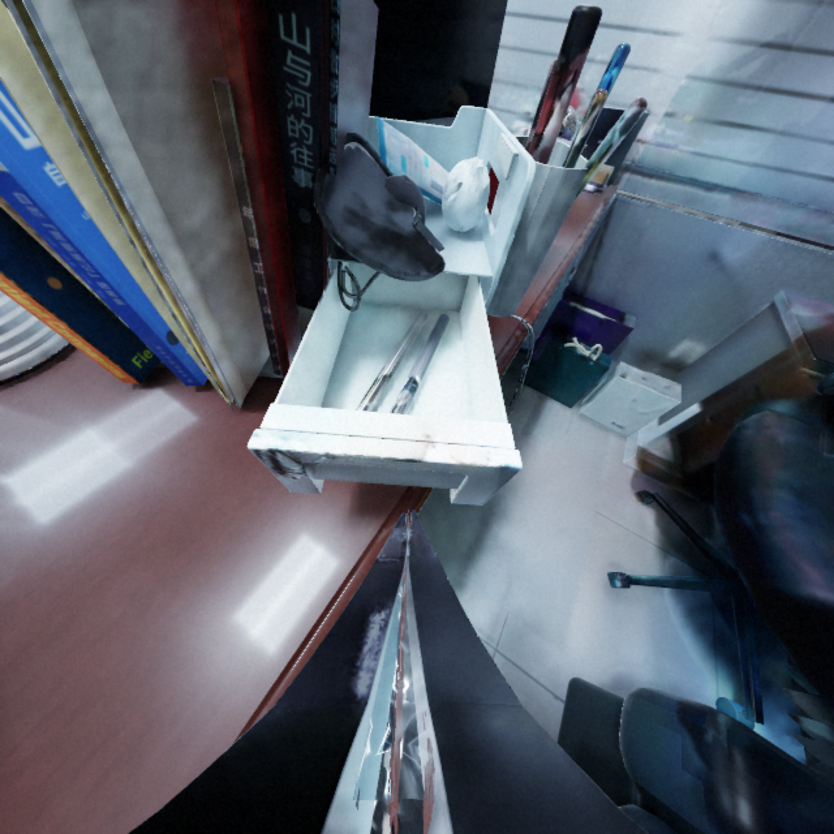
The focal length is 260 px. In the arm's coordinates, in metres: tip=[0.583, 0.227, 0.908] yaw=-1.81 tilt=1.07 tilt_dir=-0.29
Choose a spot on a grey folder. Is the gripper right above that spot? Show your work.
Grey folder: pixel (51, 26)
Spot straight below the gripper: (390, 584)
Gap right in the picture ≈ -0.114 m
Gap up in the picture ≈ 0.111 m
Picture right, in the arm's axes = (cos(yaw), sin(yaw)) = (cos(-1.81), sin(-1.81)) = (-0.237, -0.972)
Picture up, in the arm's axes = (-sin(yaw), cos(yaw)) = (0.972, -0.237)
Move = gap right * picture right + gap up * picture up = -0.114 * (-0.237, -0.972) + 0.111 * (0.972, -0.237) = (0.135, 0.085) m
New position = tip + move = (0.583, 0.227) + (0.135, 0.085) = (0.718, 0.312) m
Length of the move = sqrt(0.135^2 + 0.085^2) = 0.160 m
Lined up (within 0.02 m)? 0.160 >= 0.02, so no
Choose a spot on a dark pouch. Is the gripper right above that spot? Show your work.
Dark pouch: pixel (368, 197)
Spot straight below the gripper: (390, 584)
Gap right in the picture ≈ -0.034 m
Gap up in the picture ≈ 0.182 m
Picture right, in the arm's axes = (cos(yaw), sin(yaw)) = (cos(-1.81), sin(-1.81)) = (-0.237, -0.972)
Picture up, in the arm's axes = (-sin(yaw), cos(yaw)) = (0.972, -0.237)
Move = gap right * picture right + gap up * picture up = -0.034 * (-0.237, -0.972) + 0.182 * (0.972, -0.237) = (0.185, -0.010) m
New position = tip + move = (0.583, 0.227) + (0.185, -0.010) = (0.768, 0.217) m
Length of the move = sqrt(0.185^2 + (-0.010)^2) = 0.185 m
Lined up (within 0.02 m)? 0.185 >= 0.02, so no
